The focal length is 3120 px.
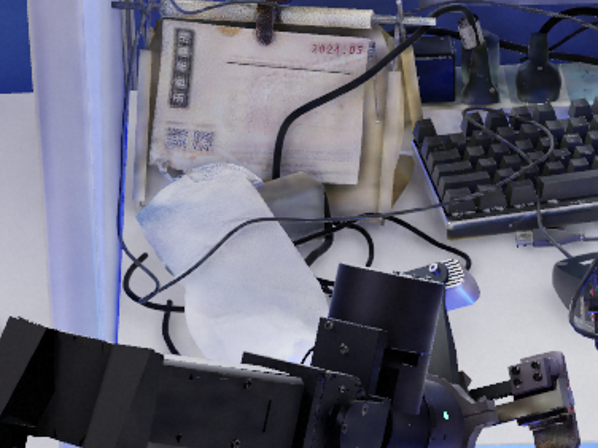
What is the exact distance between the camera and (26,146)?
98.14 inches

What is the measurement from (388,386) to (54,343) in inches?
11.27

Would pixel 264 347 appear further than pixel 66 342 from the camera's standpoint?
Yes

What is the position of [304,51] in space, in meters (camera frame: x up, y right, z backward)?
(0.129, 0.004, -2.338)

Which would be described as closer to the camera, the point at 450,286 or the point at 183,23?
the point at 450,286

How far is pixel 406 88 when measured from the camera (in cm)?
238.8

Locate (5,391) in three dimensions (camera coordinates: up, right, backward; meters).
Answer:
(-0.081, -0.141, -1.497)

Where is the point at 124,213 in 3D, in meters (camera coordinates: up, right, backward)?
(0.008, -0.133, -2.379)

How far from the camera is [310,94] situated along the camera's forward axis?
2340mm

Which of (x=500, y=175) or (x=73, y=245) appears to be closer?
(x=73, y=245)

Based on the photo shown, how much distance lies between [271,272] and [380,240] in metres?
0.150

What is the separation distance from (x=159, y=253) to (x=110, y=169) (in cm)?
7.3

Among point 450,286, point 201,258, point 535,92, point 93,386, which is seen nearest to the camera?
point 93,386

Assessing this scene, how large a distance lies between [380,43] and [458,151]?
11.6cm

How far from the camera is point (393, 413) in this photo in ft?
5.714

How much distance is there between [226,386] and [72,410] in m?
0.114

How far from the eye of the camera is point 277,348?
81.54 inches

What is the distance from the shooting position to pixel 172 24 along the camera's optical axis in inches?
92.93

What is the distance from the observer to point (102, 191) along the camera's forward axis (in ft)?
6.953

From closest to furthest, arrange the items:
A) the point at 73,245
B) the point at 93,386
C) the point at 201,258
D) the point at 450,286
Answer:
the point at 93,386 < the point at 450,286 < the point at 73,245 < the point at 201,258

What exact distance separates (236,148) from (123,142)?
0.278 metres

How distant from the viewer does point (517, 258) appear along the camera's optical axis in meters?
2.298

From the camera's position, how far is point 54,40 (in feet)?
6.295
